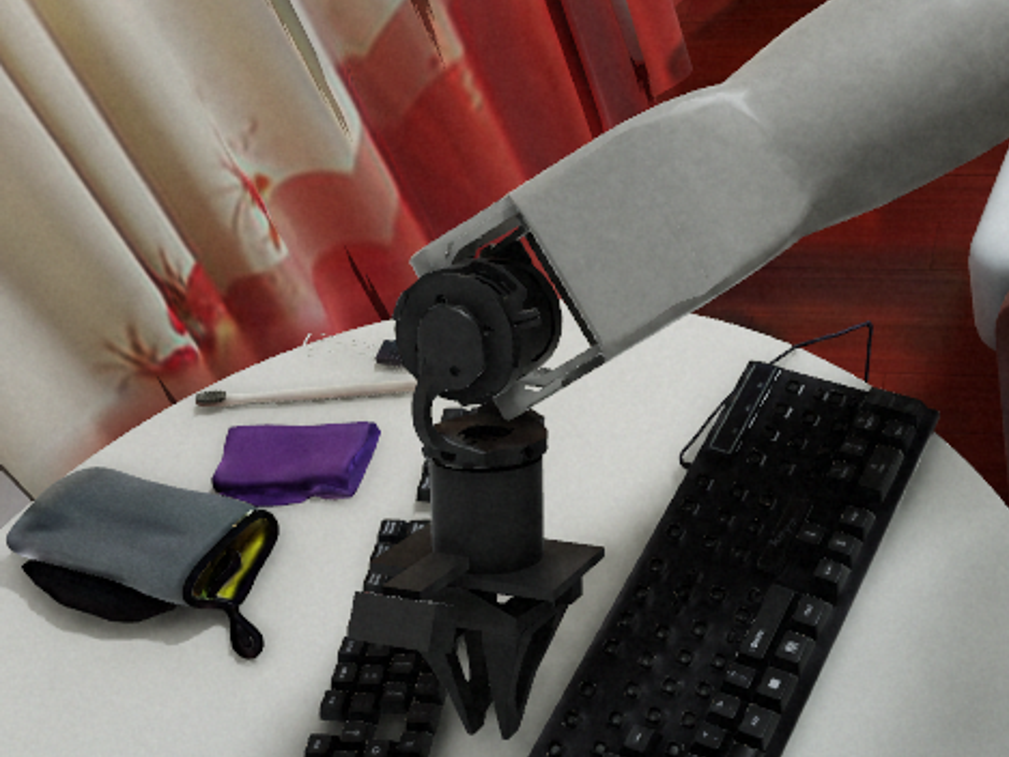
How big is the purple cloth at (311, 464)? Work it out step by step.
True size ≈ 10.7 cm
Opposite edges: (217, 466), (369, 463)
Size in pixels = √((369 − 217)² + (466 − 463)²) = 152 px
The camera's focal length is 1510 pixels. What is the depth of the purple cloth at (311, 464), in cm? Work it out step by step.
Depth = focal length × true size ÷ size in pixels = 1510 × 10.7 ÷ 152 = 106.3 cm
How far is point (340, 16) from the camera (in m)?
1.556
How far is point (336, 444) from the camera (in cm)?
100.1
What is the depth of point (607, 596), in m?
0.893
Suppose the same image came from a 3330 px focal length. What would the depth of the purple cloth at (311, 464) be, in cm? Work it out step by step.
Depth = focal length × true size ÷ size in pixels = 3330 × 10.7 ÷ 152 = 234.4 cm
